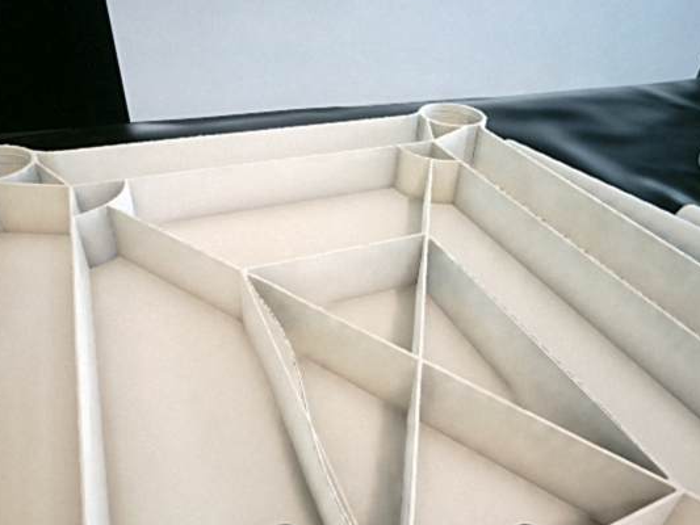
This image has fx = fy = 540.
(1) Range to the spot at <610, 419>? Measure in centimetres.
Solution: 20.2 cm
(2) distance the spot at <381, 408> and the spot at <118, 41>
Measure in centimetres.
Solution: 48.9 cm
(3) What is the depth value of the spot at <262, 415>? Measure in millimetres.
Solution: 241 mm
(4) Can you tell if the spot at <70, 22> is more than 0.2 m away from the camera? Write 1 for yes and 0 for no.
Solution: 1
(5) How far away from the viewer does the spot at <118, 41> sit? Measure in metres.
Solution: 0.555 m
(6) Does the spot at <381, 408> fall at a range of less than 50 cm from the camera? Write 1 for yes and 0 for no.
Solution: 1
